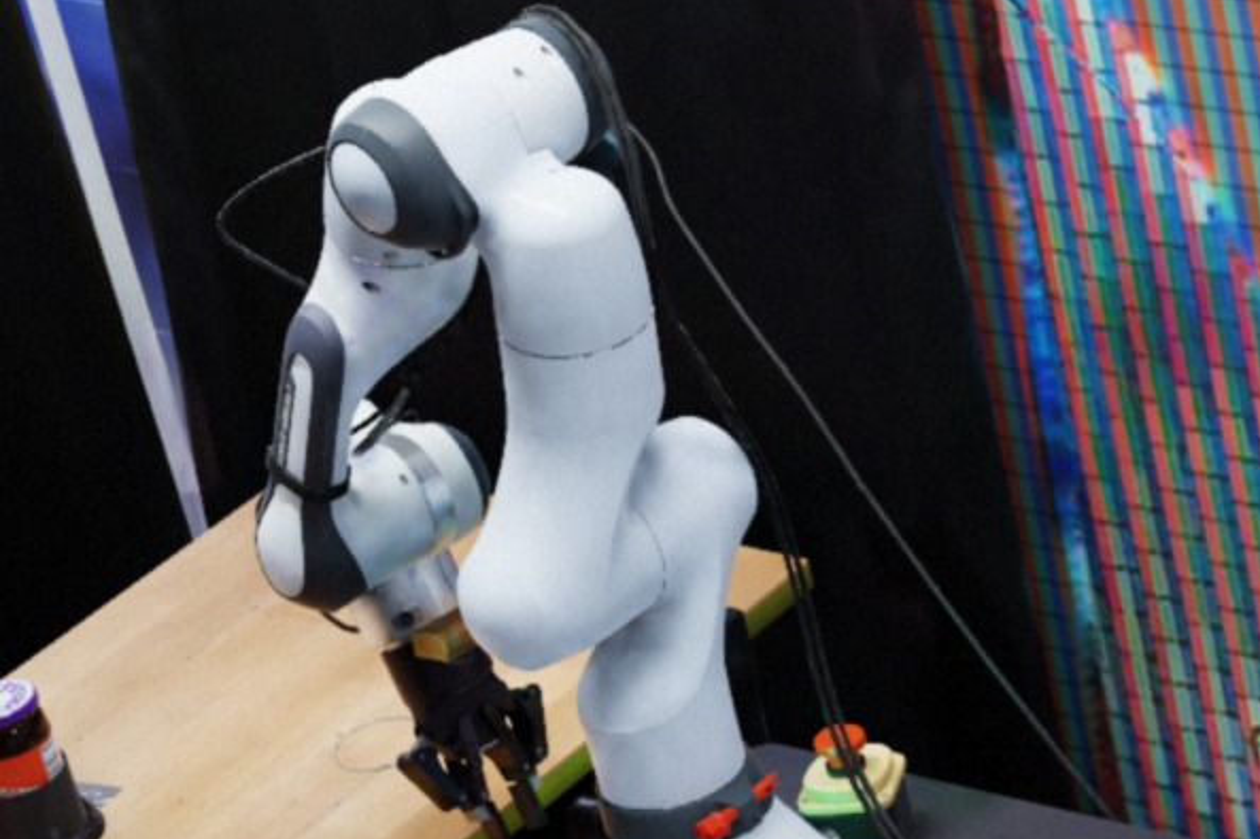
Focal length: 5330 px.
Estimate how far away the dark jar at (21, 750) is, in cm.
452.2
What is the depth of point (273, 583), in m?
3.952
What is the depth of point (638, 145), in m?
4.573
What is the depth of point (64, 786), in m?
4.327
